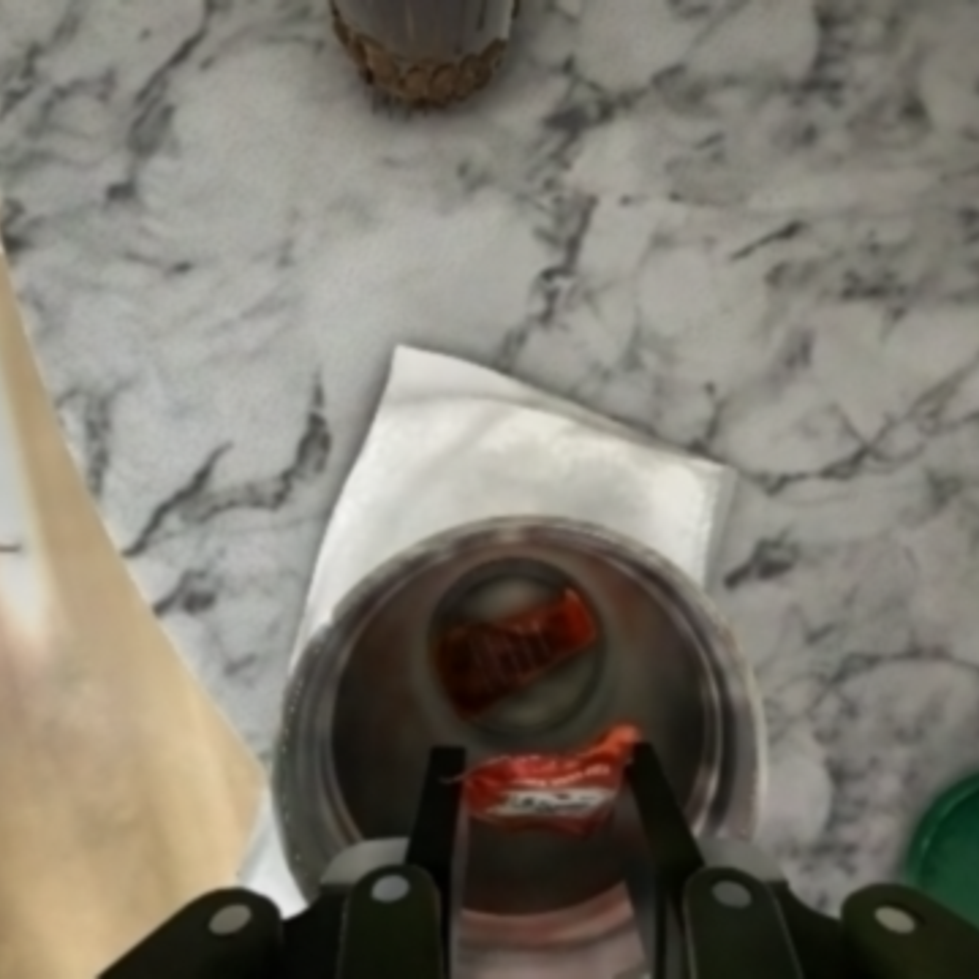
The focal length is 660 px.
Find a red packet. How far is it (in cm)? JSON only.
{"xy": [474, 683], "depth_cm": 24.0}
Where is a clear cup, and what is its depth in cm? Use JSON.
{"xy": [420, 74], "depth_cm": 24.2}
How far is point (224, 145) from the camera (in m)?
0.266
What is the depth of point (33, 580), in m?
1.001
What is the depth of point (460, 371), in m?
0.250
